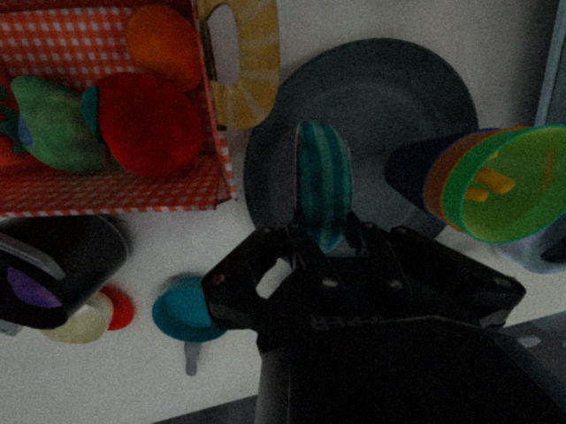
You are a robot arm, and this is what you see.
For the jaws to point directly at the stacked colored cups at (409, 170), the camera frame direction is up.
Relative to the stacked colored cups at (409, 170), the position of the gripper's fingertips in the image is lower.
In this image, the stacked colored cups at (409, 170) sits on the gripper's right.
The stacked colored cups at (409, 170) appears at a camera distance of 17 cm.
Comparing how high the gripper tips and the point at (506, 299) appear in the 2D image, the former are higher.
